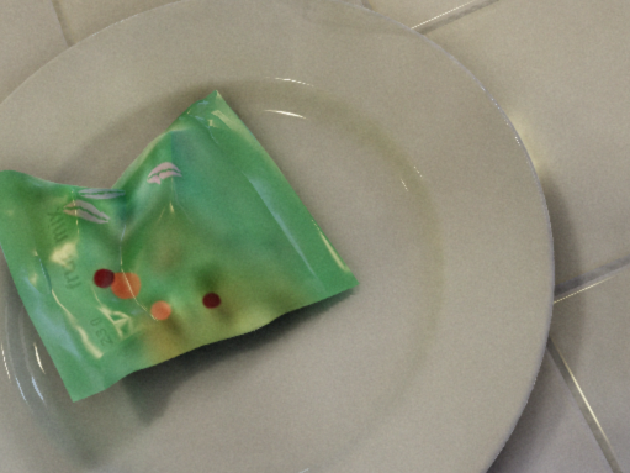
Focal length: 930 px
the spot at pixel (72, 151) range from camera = 33.1 cm
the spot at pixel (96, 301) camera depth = 28.4 cm
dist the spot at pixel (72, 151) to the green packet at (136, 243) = 5.9 cm
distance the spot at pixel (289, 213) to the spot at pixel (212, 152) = 3.4 cm
